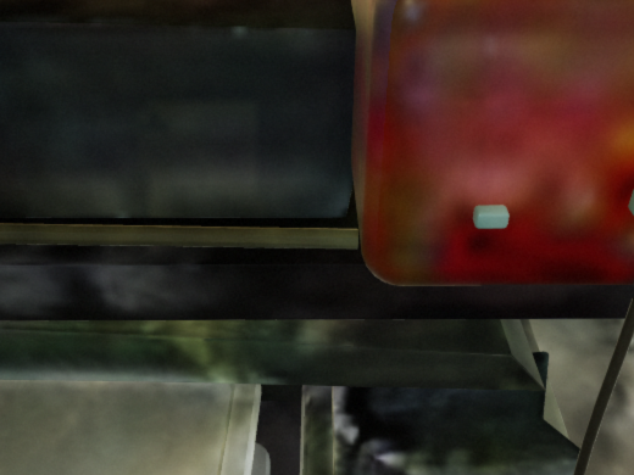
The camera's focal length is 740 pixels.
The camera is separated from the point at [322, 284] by thirty centimetres.
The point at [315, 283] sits thirty centimetres from the camera.
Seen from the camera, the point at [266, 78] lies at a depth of twenty-eight centimetres.
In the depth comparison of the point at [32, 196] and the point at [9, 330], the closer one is the point at [32, 196].
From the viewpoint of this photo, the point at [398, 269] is twenty-four centimetres away.
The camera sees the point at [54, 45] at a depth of twenty-seven centimetres.
